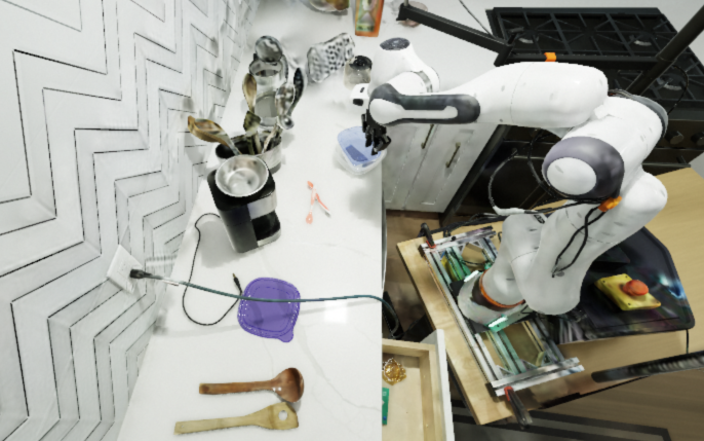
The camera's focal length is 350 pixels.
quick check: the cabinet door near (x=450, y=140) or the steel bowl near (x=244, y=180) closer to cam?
the steel bowl
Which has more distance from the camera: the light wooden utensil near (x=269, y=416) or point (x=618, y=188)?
Farther: the light wooden utensil near (x=269, y=416)
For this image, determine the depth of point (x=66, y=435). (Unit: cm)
I'd estimate 55.7 centimetres.
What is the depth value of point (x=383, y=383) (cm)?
108.1 centimetres or so.
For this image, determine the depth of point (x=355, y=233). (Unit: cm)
It's 112.0 centimetres away.
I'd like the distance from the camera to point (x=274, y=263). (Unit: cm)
Looks like 102.9 centimetres.
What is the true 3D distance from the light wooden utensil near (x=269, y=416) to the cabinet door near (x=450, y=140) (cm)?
~134.6 centimetres
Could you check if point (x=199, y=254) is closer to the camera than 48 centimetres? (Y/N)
N
